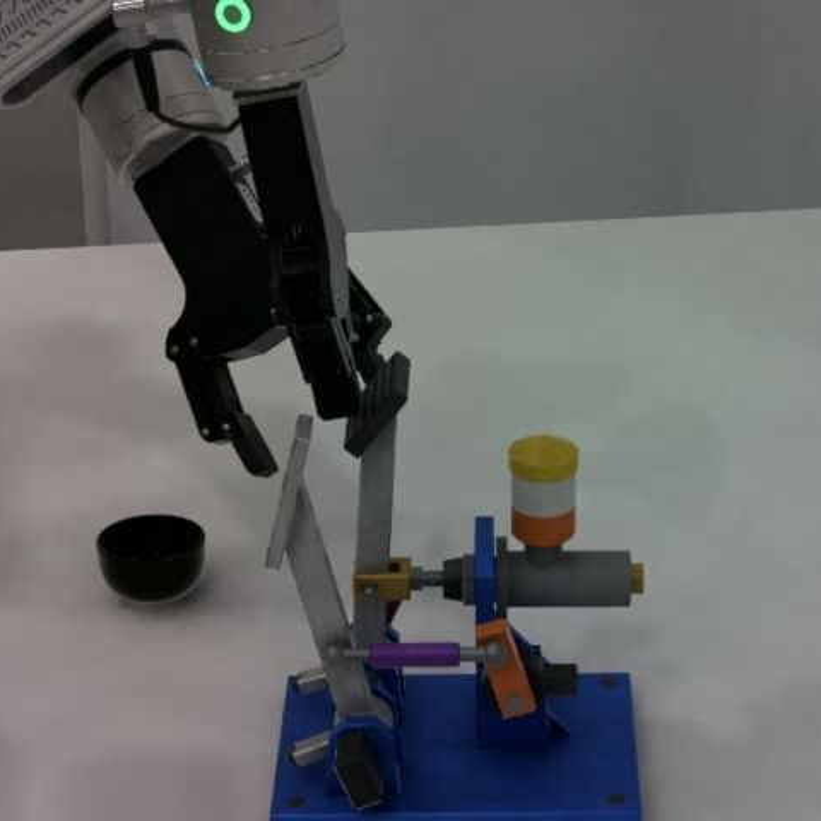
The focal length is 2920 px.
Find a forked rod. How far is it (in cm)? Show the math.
Position in the image: (389, 589)
Endpoints: (352, 578), (442, 578)
Size in pixels = 442 - 352 = 90 px
Actual size ≈ 3.8 cm
Distance = focal length · actual size / size in pixels = 2920 · 3.8 / 90 = 123.3 cm
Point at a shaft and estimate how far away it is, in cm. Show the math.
Position in the image: (354, 775)
Endpoints: (345, 734), (374, 803)
Size in pixels = √((374 - 345)² + (803 - 734)²) = 75 px
Actual size ≈ 3.1 cm
Distance = focal length · actual size / size in pixels = 2920 · 3.1 / 75 = 120.7 cm
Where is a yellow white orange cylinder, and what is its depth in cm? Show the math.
Position in the image: (532, 457)
Endpoints: (543, 434), (543, 546)
Size in pixels = 546 - 434 = 112 px
Actual size ≈ 4.7 cm
Distance = focal length · actual size / size in pixels = 2920 · 4.7 / 112 = 122.5 cm
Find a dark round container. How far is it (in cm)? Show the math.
Position in the image: (142, 546)
Endpoints: (97, 559), (205, 559)
Size in pixels = 205 - 97 = 108 px
Actual size ≈ 5.0 cm
Distance = focal length · actual size / size in pixels = 2920 · 5.0 / 108 = 135.2 cm
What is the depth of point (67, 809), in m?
1.194
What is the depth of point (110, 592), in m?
1.369
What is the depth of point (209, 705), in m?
1.271
